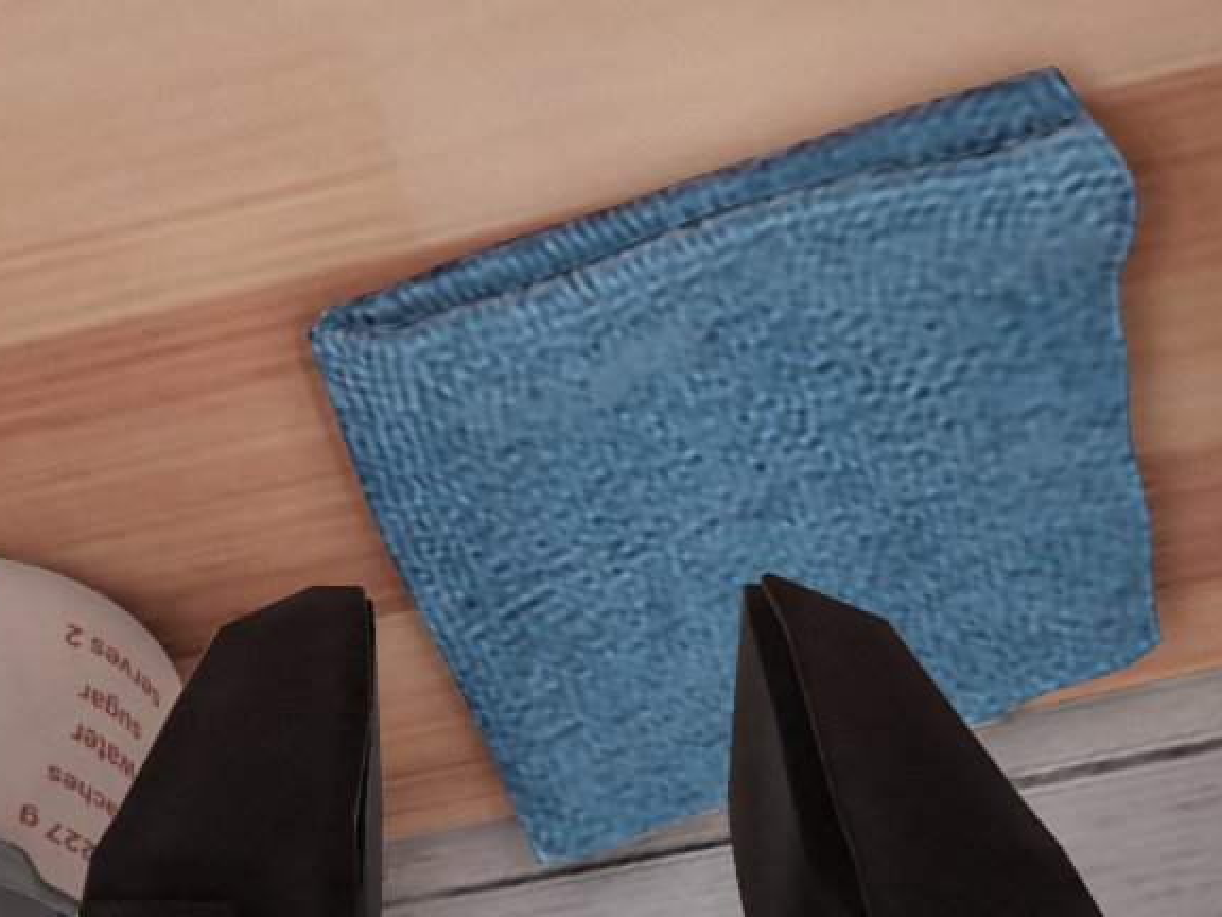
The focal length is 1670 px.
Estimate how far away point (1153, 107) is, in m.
0.212
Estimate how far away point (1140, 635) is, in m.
0.257
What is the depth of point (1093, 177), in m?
0.204
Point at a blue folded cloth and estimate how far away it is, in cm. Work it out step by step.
Location: (503, 423)
Edges: (409, 594), (1126, 352)
Size in the image = sqrt((1126 - 409)**2 + (594 - 352)**2) = 757 px
Physical size ~ 10.4 cm
Distance = focal length * physical size / size in the image = 1670 * 10.4 / 757 = 22.9 cm
